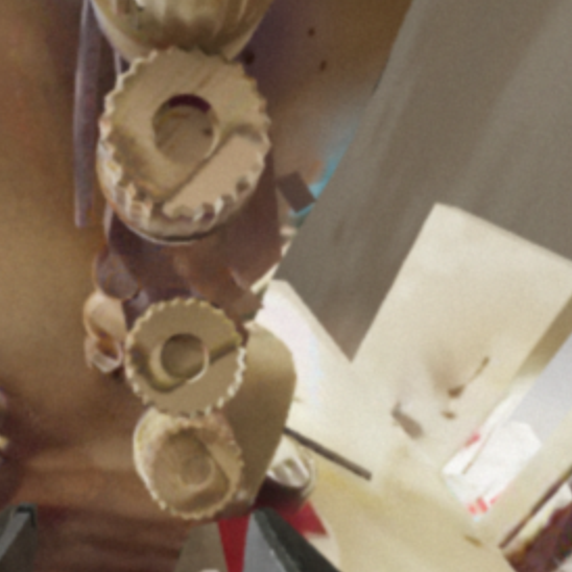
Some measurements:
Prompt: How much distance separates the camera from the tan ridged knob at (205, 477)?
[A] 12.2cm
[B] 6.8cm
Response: [A]

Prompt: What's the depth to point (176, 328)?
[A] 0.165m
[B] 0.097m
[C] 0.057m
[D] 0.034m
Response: [B]

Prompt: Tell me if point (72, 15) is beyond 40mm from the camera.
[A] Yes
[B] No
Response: [A]

